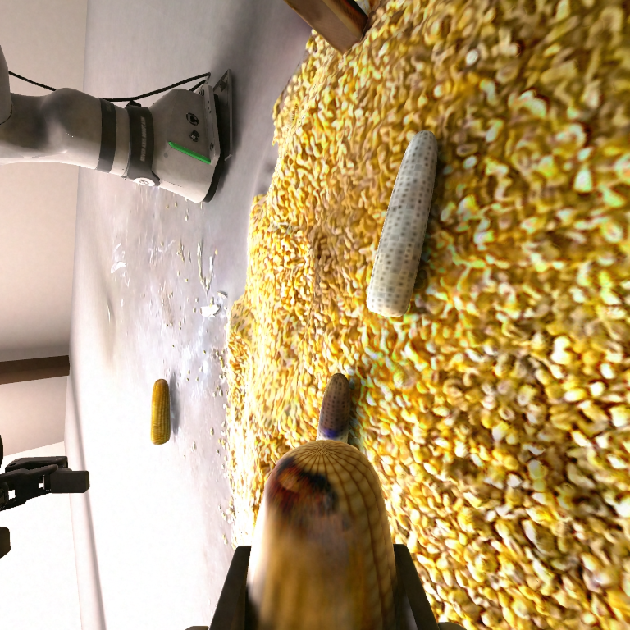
**How long is the white shelled cob located at (405,199) please (inches)?**
5.3

**Would a 2 inches slot accommodate the white shelled cob located at (405,199) widthwise? Answer yes or no.**
Yes

**Pick the farther one: the corn ear located at (161,398) or the pale bare cob located at (332,419).**
corn ear

